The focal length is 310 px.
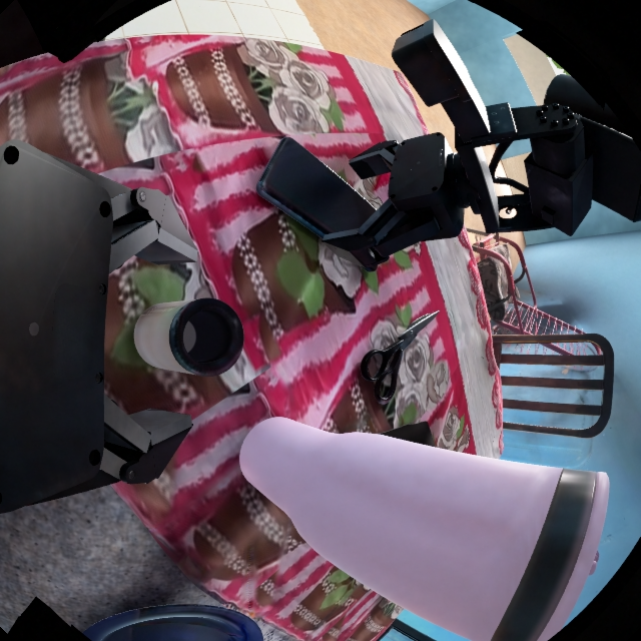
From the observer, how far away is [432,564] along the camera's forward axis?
0.273ft

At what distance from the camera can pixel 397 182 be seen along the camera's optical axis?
21.6cm

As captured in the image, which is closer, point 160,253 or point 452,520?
point 452,520

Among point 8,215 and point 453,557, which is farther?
point 453,557

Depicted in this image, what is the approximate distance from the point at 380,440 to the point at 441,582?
8.9 centimetres

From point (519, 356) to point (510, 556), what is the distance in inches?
44.95

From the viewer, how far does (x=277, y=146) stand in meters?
0.26

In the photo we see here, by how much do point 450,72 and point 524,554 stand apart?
0.706ft

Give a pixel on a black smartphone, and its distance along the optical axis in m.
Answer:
(319, 189), 0.283 m

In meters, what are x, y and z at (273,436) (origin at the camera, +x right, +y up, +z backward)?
(-0.034, -0.085, -0.212)

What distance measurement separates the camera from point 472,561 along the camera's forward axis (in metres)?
0.07

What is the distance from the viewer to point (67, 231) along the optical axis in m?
0.05

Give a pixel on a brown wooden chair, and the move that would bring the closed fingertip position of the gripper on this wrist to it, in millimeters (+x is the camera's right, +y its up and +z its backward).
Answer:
[513, 382], offset (796, -220, -809)

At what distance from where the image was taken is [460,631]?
6.5 cm

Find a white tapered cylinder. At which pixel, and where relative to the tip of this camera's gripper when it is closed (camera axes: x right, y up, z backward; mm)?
[177,336], offset (23, 4, 50)

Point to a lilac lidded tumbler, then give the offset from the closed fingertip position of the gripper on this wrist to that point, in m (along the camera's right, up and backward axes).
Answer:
(461, 518), offset (0.130, -0.065, 0.068)

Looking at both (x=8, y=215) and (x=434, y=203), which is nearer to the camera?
(x=8, y=215)

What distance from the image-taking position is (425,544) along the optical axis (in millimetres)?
90

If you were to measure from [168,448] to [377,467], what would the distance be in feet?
0.32

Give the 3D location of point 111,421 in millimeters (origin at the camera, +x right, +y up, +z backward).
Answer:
(-72, -35, -84)

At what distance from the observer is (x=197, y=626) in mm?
170

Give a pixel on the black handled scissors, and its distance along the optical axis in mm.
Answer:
(406, 341), 371 mm
